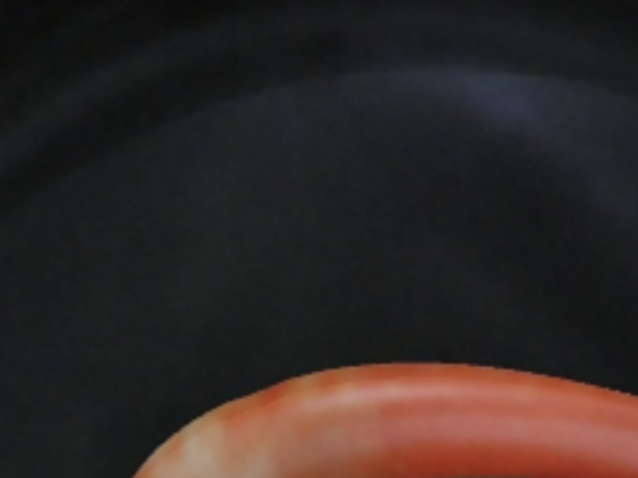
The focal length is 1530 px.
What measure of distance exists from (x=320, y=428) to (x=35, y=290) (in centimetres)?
7.5

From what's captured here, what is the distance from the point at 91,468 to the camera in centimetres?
17.3

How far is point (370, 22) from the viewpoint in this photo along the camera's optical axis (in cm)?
17.6

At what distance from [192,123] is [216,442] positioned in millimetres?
72

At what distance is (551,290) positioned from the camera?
169 mm

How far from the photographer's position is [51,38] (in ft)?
0.567

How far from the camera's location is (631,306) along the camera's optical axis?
16.7 centimetres

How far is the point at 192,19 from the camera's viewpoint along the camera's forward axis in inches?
6.95

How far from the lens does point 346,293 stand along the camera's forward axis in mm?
172

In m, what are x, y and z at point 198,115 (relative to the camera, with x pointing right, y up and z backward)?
(-0.014, 0.014, -0.177)

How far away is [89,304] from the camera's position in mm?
176

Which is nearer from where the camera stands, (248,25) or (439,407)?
(439,407)

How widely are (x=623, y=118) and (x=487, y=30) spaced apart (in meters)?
0.018

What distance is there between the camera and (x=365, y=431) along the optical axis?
0.109 m

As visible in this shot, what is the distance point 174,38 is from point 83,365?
1.54 inches

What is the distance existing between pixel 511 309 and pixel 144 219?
43 mm

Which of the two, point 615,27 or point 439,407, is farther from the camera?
point 615,27

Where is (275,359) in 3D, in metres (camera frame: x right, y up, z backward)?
(-0.005, -0.014, -0.172)

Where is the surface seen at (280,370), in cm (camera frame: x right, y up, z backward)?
(-0.4, -1.5, -17.2)
